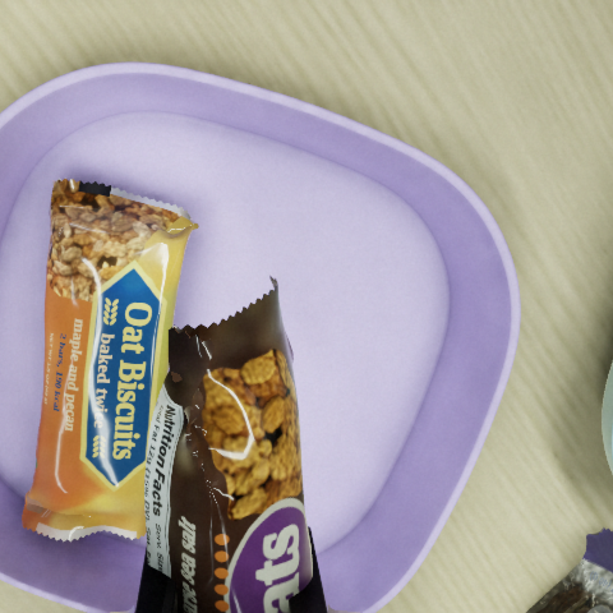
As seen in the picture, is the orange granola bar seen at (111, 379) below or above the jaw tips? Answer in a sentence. In the picture, the orange granola bar seen at (111, 379) is above the jaw tips.
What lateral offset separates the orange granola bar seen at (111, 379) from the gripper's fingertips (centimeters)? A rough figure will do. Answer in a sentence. The left/right gap between the gripper fingers and the orange granola bar seen at (111, 379) measures 4 cm left.
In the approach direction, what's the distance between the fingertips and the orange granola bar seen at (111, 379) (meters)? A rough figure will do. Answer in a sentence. In the pointing direction, the distance still to close between the jaws and the orange granola bar seen at (111, 379) is 0.08 m.
